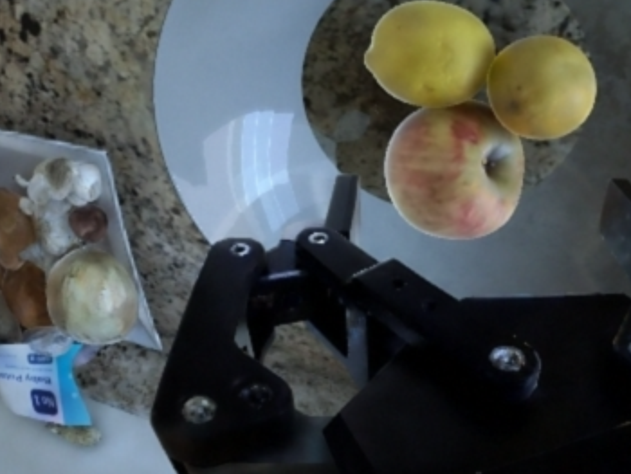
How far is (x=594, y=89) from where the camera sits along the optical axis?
0.687 ft

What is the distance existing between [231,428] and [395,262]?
4.8 centimetres

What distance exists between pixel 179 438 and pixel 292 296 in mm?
58

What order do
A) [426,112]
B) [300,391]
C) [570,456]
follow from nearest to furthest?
1. [570,456]
2. [426,112]
3. [300,391]

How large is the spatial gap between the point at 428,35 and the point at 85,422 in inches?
19.72

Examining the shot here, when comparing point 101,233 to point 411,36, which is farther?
point 101,233

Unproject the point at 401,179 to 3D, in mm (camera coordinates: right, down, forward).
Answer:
(45, -30, 250)

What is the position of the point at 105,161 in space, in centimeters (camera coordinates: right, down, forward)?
(-16.5, -5.3, 35.1)

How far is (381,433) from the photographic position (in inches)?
2.81

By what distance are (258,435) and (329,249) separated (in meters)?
0.050

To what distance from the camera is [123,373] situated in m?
0.522

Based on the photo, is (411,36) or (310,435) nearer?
(310,435)

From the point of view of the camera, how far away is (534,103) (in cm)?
20.4

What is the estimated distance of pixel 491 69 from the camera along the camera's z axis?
22.0 cm

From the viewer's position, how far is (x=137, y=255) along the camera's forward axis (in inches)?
18.31

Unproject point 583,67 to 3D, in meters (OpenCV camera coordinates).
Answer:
(0.132, -0.082, 0.202)

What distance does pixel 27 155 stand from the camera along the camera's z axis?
399mm

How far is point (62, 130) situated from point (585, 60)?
398mm

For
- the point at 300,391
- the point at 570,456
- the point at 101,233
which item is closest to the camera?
the point at 570,456

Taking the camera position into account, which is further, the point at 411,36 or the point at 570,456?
the point at 411,36

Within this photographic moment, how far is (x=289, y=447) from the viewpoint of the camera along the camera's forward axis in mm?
77

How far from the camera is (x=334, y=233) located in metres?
0.118

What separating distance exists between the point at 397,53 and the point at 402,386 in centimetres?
18.0
